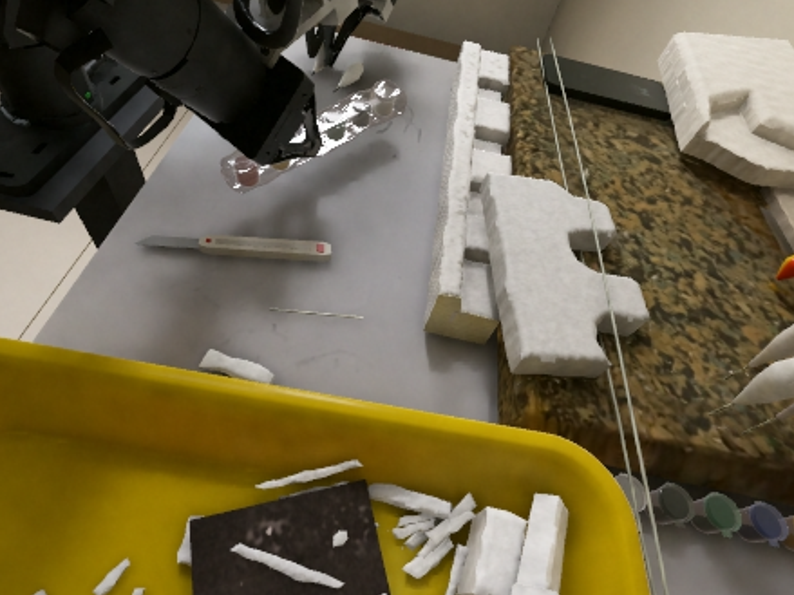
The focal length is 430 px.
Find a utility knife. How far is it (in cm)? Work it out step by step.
Pixel: (216, 248)
Opposite edges: (143, 240), (330, 252)
Size in the image = √((330 − 143)² + (252 − 240)²) = 187 px
True size ≈ 14.3 cm
Distance from the camera = focal length × true size ÷ size in the image = 430 × 14.3 ÷ 187 = 32.9 cm
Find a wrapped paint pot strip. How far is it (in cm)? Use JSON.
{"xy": [241, 176], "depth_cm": 33.2}
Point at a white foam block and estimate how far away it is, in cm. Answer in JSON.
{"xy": [715, 82], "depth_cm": 45.3}
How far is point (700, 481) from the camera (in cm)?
29.1
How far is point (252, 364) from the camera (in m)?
0.282
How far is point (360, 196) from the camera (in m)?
0.406
